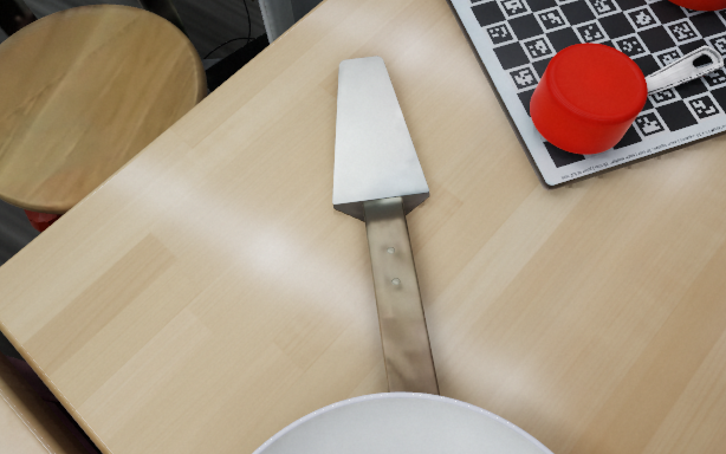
Given the surface at <361, 447> and the red measuring cup at <589, 112>, the farther one from the lens is the red measuring cup at <589, 112>.
The camera is separated from the metal spatula at <384, 144> by 0.361 metres.
Along the camera's viewing axis, the surface at <263, 239> is 0.347 metres out.
Seen from the camera, of the surface at <488, 75> and the surface at <526, 333> the further one is the surface at <488, 75>.
Measured in 3D, the distance from the metal spatula at <384, 144> to the red measuring cup at <589, 112> is 0.122 metres.
The surface at <133, 386> lies at roughly 0.314 metres from the camera.
The Euclidean distance from the surface at <694, 383> to the surface at <488, 75> measures 0.224 metres.
